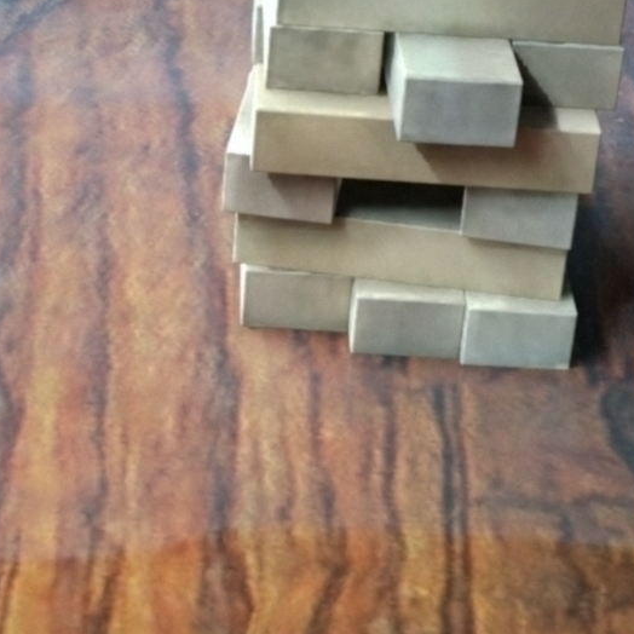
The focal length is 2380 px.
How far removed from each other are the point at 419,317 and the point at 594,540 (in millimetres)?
78

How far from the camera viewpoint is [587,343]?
1.802 feet

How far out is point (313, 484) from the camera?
0.49 meters

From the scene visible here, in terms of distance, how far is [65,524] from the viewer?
469 millimetres

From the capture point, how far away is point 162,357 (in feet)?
1.73

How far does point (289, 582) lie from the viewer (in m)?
0.46

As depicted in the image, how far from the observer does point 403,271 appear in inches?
21.05

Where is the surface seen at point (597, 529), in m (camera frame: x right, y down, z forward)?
(0.057, 0.043, 0.482)

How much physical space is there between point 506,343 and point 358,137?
62mm

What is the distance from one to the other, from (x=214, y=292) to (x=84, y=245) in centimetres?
3.7

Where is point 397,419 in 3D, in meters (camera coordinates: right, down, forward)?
(0.017, 0.022, 0.513)

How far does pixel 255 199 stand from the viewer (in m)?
0.52

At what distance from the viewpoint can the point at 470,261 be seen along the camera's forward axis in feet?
1.75
